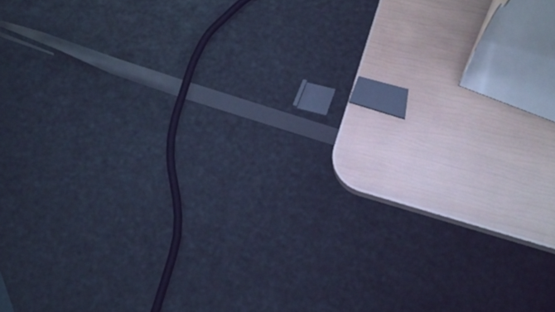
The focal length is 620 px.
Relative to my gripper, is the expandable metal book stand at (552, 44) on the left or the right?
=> right
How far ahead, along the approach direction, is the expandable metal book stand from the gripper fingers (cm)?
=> 37.1
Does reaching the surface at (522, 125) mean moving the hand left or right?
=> right
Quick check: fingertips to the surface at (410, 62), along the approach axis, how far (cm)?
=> 36.5
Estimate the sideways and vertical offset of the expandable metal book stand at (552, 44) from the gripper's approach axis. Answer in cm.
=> right by 17.7 and down by 11.9
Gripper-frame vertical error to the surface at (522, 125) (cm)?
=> down by 16.4
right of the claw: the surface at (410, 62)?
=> Yes.
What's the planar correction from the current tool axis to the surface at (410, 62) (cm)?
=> right by 7.2 and down by 13.1
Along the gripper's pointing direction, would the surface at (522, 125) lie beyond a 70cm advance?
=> No.
